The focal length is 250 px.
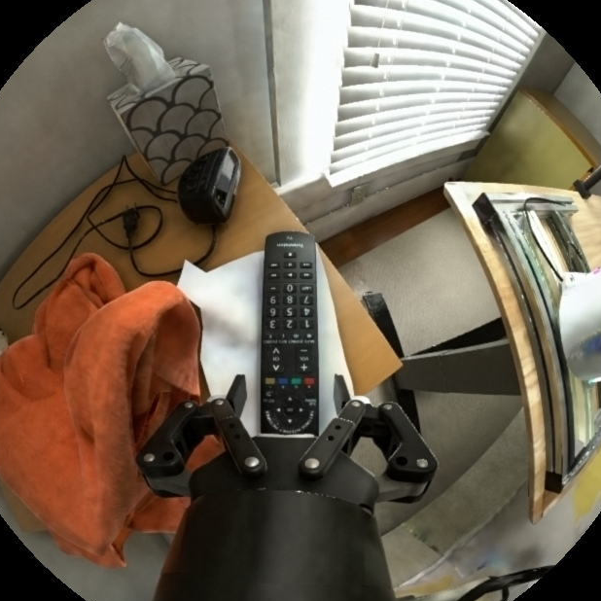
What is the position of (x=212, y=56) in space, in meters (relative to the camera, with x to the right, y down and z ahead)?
(-0.136, -0.379, 0.245)

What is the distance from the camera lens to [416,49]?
291mm

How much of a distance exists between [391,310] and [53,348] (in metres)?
1.066

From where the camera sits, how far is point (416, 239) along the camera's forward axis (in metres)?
1.121

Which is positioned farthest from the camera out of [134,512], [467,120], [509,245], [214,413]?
[467,120]

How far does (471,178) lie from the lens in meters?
1.103

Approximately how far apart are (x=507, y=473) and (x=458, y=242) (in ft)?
3.571

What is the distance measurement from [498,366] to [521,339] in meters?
0.117

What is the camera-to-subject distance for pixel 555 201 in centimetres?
29.6

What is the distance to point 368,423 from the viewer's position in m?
0.133

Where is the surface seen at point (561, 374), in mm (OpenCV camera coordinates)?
(379, 107, 213)

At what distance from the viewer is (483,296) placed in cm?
103.7

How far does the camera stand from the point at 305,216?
86.5 cm

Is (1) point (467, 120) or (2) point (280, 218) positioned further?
(1) point (467, 120)

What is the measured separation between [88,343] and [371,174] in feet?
2.867

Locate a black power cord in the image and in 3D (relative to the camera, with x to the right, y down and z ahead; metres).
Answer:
(128, 227), at (-0.213, -0.091, 0.254)

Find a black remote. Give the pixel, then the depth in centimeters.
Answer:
[295,308], 21.3 centimeters

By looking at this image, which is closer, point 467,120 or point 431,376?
point 431,376

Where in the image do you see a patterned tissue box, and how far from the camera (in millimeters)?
[191, 133], 250 millimeters

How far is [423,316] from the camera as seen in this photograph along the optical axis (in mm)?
1013
